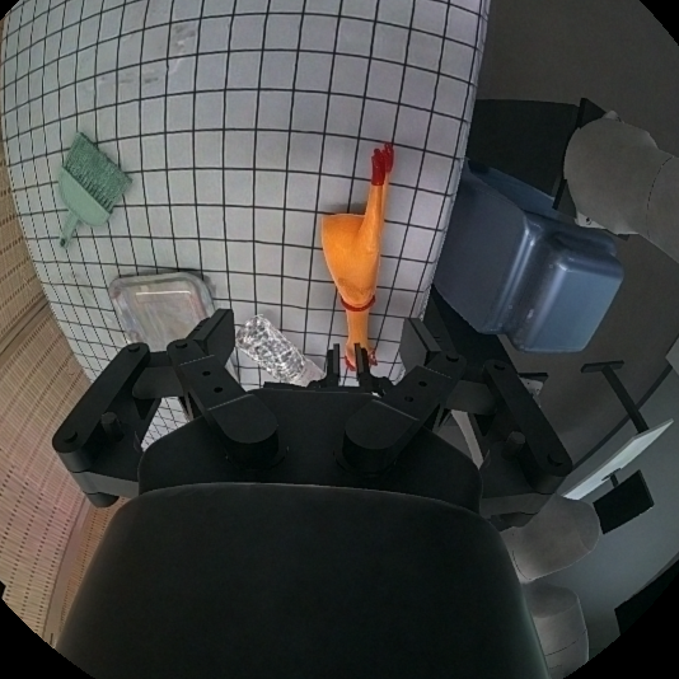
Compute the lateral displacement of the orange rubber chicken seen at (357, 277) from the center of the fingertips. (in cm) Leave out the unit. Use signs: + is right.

+3.7

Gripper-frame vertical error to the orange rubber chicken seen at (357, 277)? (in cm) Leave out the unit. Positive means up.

-2.1

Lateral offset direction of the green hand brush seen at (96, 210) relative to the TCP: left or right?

left

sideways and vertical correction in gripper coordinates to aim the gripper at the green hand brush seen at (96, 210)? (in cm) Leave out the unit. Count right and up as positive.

[-32.0, +7.7]

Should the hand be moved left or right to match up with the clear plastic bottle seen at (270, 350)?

left

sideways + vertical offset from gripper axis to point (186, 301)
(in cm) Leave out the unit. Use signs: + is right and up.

[-20.8, -7.9]

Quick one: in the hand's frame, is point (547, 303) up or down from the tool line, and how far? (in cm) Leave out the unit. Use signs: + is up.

-7.0

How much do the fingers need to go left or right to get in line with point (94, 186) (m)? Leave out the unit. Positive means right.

-0.312

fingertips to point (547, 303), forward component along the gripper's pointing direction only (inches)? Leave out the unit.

8.8

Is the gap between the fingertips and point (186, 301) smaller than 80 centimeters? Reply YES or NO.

YES

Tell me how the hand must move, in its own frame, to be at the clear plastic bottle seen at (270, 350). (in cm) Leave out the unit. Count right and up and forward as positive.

[-7.4, -13.8, +21.9]

